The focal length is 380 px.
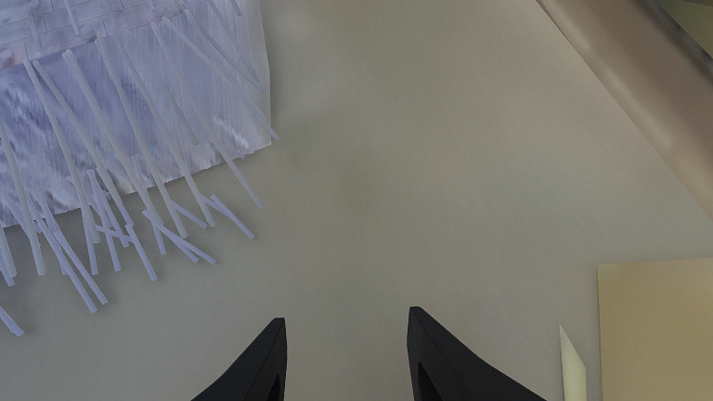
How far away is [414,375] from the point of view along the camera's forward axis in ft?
0.33

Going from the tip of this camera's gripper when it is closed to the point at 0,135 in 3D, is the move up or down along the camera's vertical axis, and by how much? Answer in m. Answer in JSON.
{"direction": "up", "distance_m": 0.067}

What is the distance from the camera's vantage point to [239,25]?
250mm

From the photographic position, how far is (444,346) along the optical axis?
0.08m

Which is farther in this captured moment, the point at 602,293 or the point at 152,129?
the point at 152,129

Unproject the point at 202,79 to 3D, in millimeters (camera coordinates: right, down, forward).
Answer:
(-95, -75, 235)

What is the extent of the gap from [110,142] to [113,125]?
47mm

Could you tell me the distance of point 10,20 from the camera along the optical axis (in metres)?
0.20

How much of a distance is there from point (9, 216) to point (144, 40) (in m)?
0.12

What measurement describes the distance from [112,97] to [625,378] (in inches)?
11.88

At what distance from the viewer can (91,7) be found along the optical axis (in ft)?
0.67

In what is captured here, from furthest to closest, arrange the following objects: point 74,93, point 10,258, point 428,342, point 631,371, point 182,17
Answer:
point 182,17 > point 74,93 > point 631,371 > point 10,258 > point 428,342

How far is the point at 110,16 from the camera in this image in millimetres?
199

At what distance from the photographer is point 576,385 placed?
0.18 m

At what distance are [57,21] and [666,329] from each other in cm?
35.0

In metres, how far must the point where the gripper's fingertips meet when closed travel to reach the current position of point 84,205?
0.13

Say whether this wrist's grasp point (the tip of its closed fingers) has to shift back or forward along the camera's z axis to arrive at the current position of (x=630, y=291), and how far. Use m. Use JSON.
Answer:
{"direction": "forward", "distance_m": 0.090}

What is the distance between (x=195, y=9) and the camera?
0.24 m

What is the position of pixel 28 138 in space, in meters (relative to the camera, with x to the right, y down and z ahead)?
(-0.172, -0.032, 0.200)

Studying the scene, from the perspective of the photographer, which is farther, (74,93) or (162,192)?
(74,93)

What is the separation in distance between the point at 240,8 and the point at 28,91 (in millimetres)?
131

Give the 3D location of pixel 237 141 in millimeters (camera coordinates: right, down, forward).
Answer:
(-74, -37, 238)

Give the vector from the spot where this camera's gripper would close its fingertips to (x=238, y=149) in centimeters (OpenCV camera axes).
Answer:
(-7.1, -6.9, 12.8)

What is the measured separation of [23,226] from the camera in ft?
0.66

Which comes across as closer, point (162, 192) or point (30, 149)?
point (162, 192)

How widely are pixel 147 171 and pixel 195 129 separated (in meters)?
0.04

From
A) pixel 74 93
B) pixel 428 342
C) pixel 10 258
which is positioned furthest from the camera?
pixel 74 93
